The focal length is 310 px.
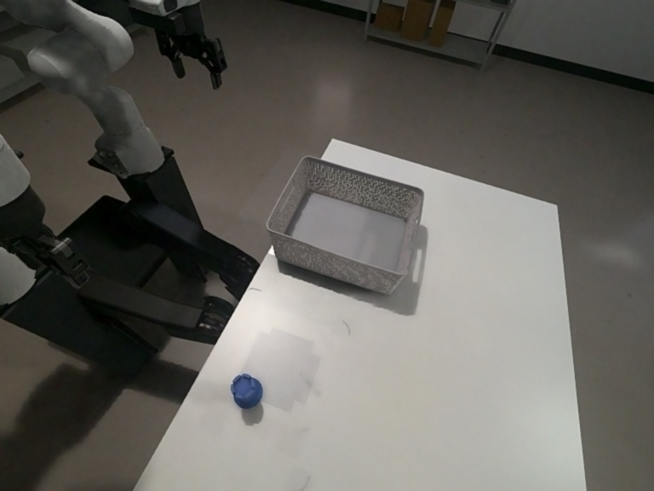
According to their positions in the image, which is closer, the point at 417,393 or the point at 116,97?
the point at 417,393

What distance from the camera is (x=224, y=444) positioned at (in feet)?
1.875

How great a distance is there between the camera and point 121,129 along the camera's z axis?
88.5cm

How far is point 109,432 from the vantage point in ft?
3.901

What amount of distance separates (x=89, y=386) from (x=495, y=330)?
1525mm

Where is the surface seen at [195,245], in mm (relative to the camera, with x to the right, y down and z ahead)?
(-440, -1, 1032)

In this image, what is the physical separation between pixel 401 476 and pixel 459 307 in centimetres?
38.6

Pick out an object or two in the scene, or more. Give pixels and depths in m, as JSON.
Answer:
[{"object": "grey container", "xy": [330, 229], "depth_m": 0.865}]

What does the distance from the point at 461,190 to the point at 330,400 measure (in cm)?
75.3

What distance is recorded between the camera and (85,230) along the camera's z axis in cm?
116.3

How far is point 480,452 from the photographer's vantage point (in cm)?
59.7

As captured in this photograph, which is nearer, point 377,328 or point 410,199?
point 377,328

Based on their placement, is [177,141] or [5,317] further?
[177,141]

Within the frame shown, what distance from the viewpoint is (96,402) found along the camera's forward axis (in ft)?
4.071

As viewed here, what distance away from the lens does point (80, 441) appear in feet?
3.830

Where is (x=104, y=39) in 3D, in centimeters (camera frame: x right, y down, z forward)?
(-54.2, -50.1, 75.2)

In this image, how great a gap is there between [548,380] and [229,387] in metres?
0.691

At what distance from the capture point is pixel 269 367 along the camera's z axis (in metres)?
0.652
